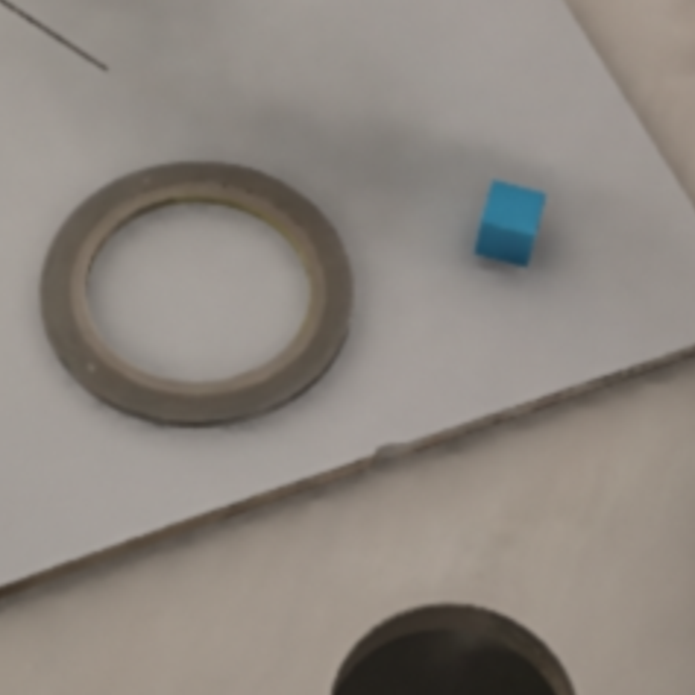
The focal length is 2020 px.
Q1. depth from camera for the blue cube @ [508, 244]
Give it in cm. Use a full sentence.
A1. From where the picture was taken, the blue cube @ [508, 244] is about 70.9 centimeters away.

Q2. Depth reading at pixel [200, 429] (cm)? Use a full sentence.
A2. Pixel [200, 429] sits 67.2 centimeters from the camera.

Q3. Any idea how far pixel [620, 514] is from the blue cube @ [508, 244] (cm)? Use a full sentence.
A3. The blue cube @ [508, 244] lies at a distance from pixel [620, 514] of about 10.4 centimeters.

Q4. Any idea how far pixel [200, 429] is from pixel [124, 693] (cm)? Use a full sentence.
A4. The direct distance between pixel [200, 429] and pixel [124, 693] works out to 9.2 centimeters.

Q5. what depth is pixel [620, 514] at
Give it in cm. Use a full sentence.
A5. The photo places pixel [620, 514] at a depth of 67.7 centimeters.

Q6. What is the Euclidean distance between pixel [306, 259] and pixel [27, 344] (cm)? Use a full sentence.
A6. The 3D distance between pixel [306, 259] and pixel [27, 344] comes to 10.0 centimeters.

